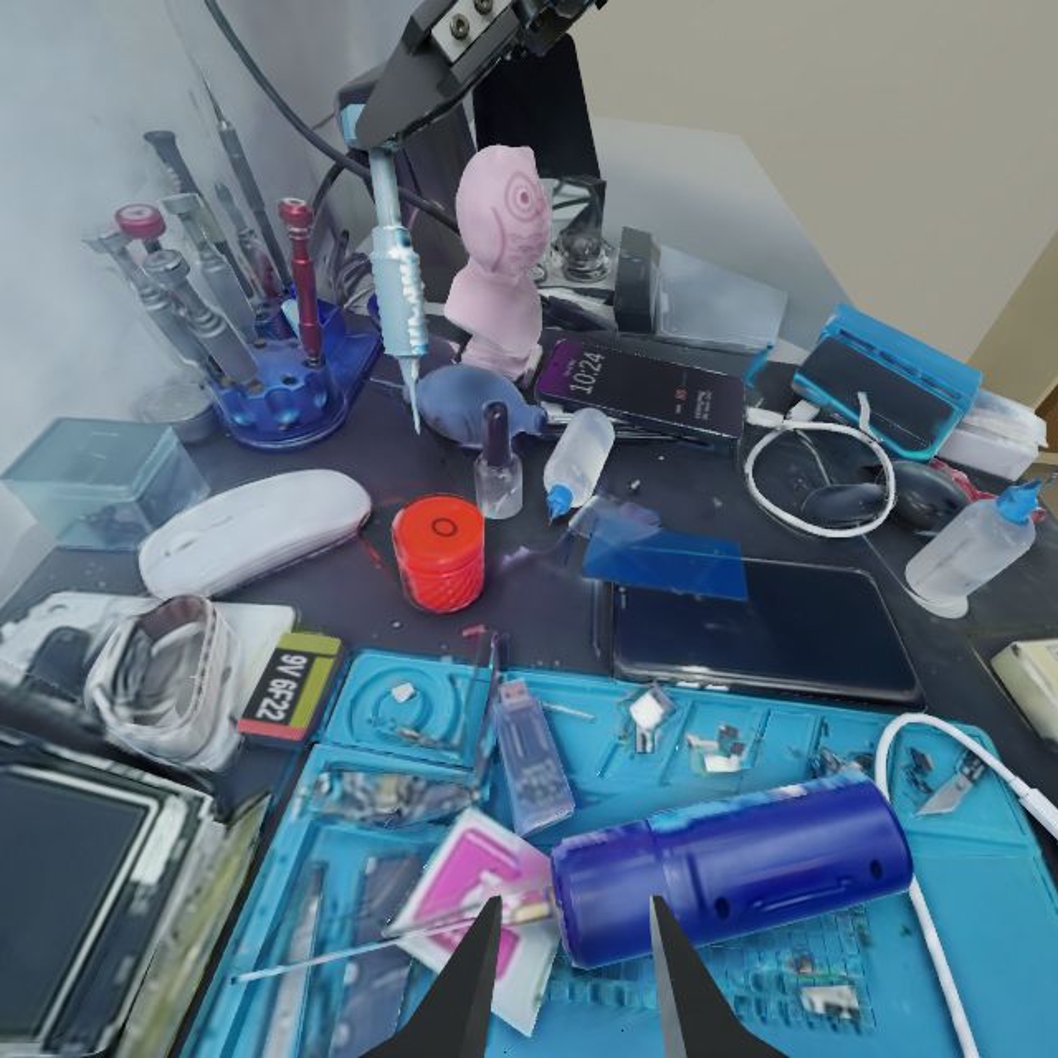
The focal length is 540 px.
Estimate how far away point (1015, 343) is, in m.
1.516
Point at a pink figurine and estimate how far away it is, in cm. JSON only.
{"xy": [503, 190], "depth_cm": 33.8}
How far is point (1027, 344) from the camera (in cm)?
147.6
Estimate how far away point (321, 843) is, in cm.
20.0
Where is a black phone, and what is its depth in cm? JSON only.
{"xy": [767, 643], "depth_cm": 26.7}
